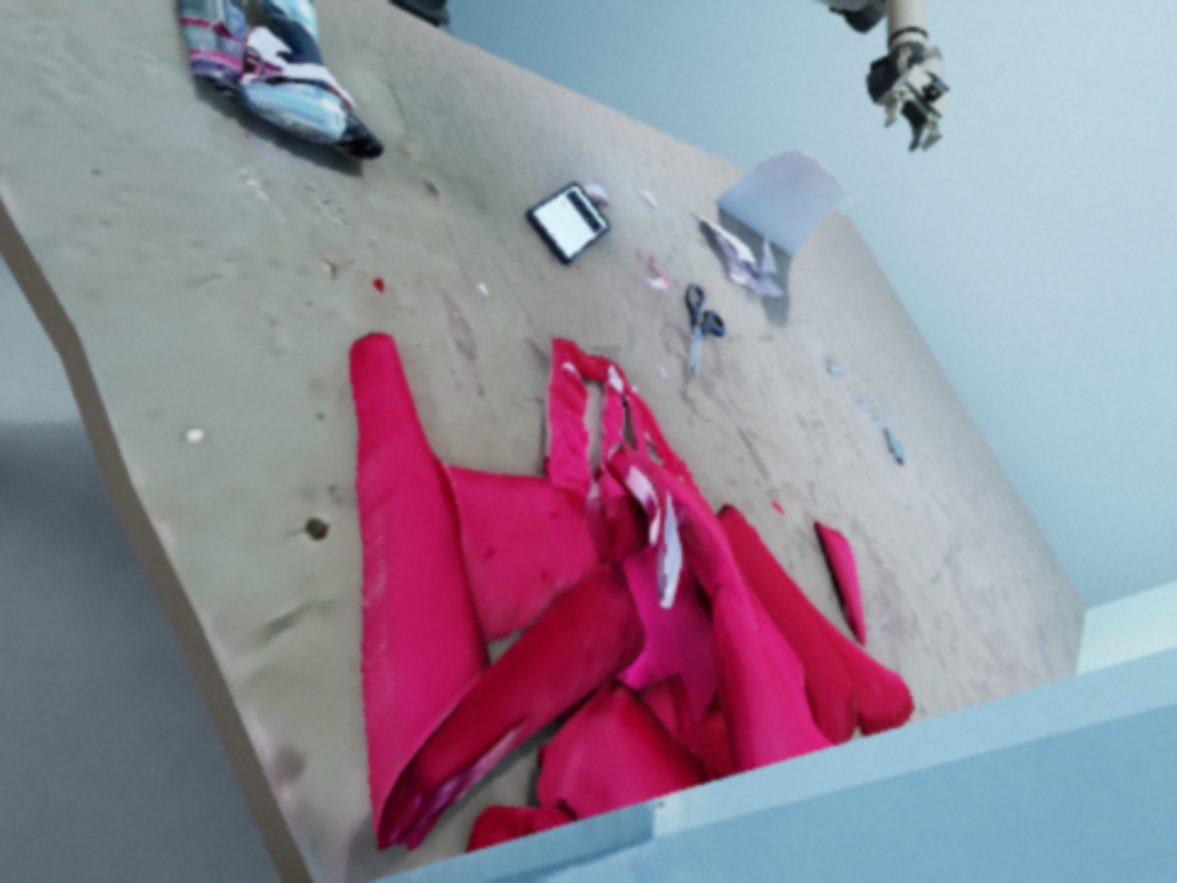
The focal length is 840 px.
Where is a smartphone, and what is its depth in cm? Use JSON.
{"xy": [570, 239], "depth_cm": 102.5}
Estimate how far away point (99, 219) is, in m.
0.563
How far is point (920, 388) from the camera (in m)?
2.019
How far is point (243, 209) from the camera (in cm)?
66.5
